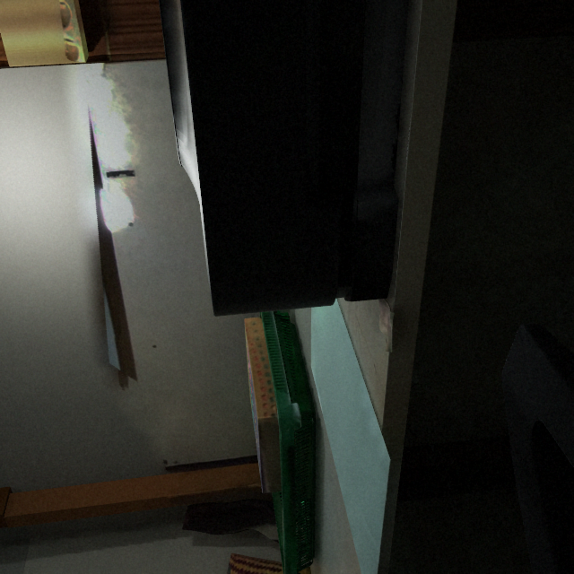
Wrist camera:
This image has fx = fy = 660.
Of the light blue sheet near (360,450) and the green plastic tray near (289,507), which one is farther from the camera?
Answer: The green plastic tray.
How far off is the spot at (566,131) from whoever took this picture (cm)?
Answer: 94.3cm.
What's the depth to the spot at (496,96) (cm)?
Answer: 89.9cm.
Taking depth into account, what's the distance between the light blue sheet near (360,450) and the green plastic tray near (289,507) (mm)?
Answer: 372mm.
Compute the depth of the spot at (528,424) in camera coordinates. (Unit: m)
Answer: 0.100m.
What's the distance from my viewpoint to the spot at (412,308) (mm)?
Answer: 411mm.
